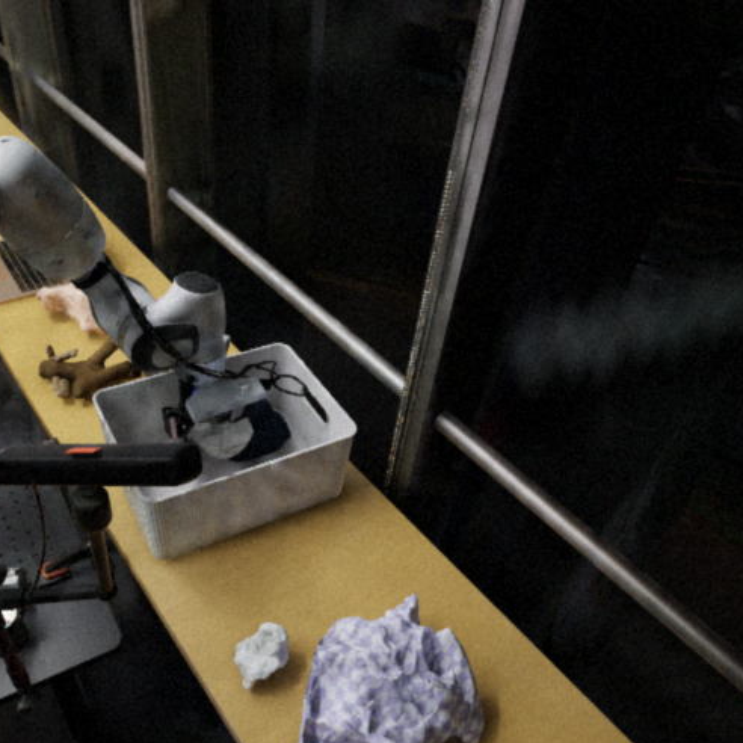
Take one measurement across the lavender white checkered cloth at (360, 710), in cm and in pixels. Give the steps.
Physical size ≈ 25.0 cm
Endpoints: (300, 732), (472, 672)
Size in the image = √((472 − 300)² + (732 − 672)²) = 182 px
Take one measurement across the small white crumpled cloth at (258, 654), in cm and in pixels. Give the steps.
Physical size ≈ 8.4 cm
Endpoints: (238, 668), (288, 634)
Size in the image = √((288 − 238)² + (668 − 634)²) = 60 px
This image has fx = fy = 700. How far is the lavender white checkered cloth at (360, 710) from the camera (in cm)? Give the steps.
Depth = focal length × physical size ÷ size in the image = 700 × 25.0 ÷ 182 = 96.2 cm
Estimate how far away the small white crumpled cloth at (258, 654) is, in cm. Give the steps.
Depth = focal length × physical size ÷ size in the image = 700 × 8.4 ÷ 60 = 98.0 cm
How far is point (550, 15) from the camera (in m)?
0.793
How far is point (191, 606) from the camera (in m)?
1.103
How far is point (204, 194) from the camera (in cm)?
185.4
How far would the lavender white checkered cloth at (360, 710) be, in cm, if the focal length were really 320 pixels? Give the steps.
Depth = focal length × physical size ÷ size in the image = 320 × 25.0 ÷ 182 = 44.0 cm
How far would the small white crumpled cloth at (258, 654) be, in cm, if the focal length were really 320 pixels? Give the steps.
Depth = focal length × physical size ÷ size in the image = 320 × 8.4 ÷ 60 = 44.8 cm
